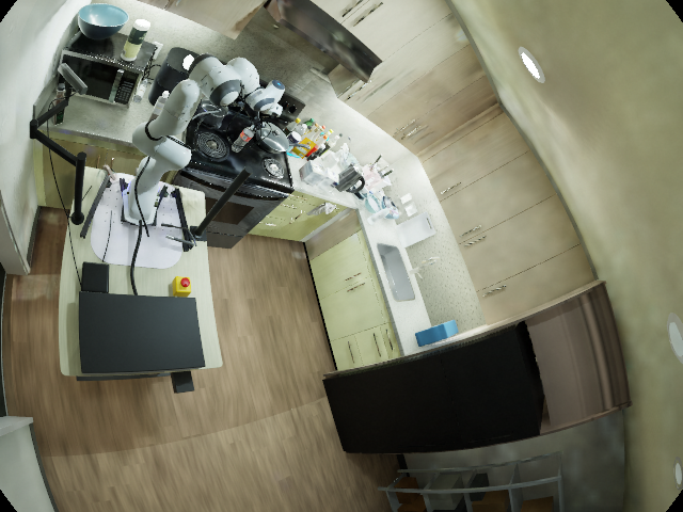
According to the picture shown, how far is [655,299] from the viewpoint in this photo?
1.794 ft

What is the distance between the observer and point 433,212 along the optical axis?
266.2 cm

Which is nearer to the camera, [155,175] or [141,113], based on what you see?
[155,175]

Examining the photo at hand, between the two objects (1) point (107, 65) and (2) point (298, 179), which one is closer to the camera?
(1) point (107, 65)

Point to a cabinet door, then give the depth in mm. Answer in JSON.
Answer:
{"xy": [348, 268], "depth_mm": 2506}

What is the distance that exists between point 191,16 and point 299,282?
7.790 ft

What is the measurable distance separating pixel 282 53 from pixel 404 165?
181.4cm

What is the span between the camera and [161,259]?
105.9 centimetres

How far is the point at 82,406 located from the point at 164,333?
1047 mm

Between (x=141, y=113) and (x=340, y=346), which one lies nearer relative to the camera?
(x=141, y=113)

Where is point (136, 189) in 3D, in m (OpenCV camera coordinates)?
(-0.742, -0.241, 0.824)

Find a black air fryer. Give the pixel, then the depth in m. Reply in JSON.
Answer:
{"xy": [174, 67], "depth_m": 1.081}

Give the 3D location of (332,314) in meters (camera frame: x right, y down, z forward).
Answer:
(-0.084, 0.536, 2.587)

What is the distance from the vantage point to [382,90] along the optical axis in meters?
1.64

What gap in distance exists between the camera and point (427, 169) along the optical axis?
94.79 inches

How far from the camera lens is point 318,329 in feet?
8.85

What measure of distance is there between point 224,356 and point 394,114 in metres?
2.17

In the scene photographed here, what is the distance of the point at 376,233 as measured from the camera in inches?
98.38

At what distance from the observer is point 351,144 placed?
2541mm
